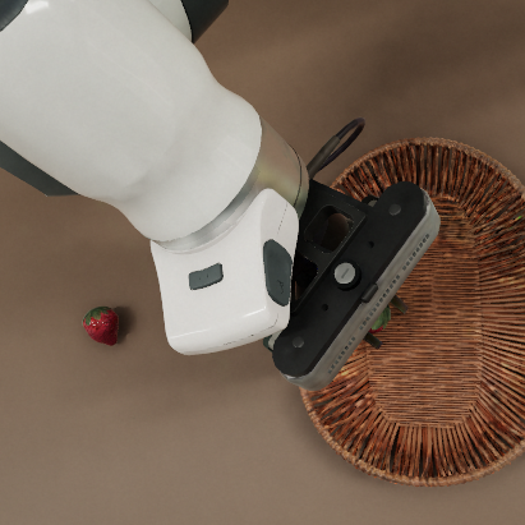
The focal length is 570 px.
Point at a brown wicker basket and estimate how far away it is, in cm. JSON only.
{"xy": [428, 385], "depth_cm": 46.3}
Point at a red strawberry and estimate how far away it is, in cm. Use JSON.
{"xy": [101, 328], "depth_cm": 52.2}
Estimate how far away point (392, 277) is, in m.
0.29
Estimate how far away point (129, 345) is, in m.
0.54
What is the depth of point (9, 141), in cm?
22.5
